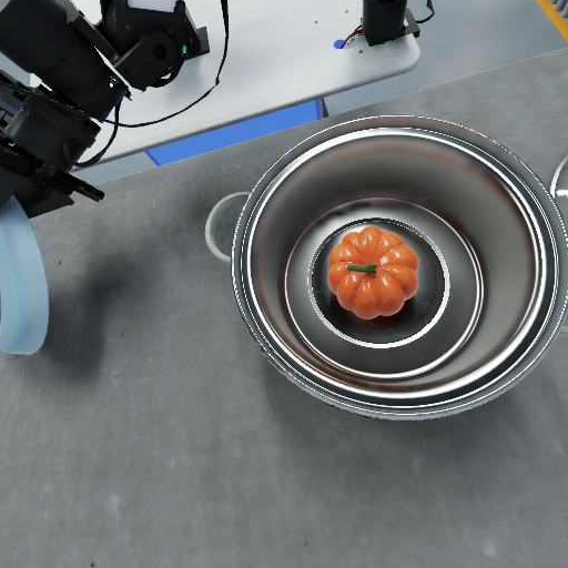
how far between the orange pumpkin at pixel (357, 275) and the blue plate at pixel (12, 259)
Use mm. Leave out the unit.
316
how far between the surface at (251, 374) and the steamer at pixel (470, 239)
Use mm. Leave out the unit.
266
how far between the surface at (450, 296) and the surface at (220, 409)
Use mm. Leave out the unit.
266
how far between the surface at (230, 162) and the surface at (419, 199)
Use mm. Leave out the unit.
269
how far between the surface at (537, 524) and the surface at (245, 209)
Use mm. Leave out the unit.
361
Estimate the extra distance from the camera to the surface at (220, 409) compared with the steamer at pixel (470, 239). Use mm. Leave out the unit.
54
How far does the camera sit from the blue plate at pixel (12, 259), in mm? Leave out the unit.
294
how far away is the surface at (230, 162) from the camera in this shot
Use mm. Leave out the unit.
452
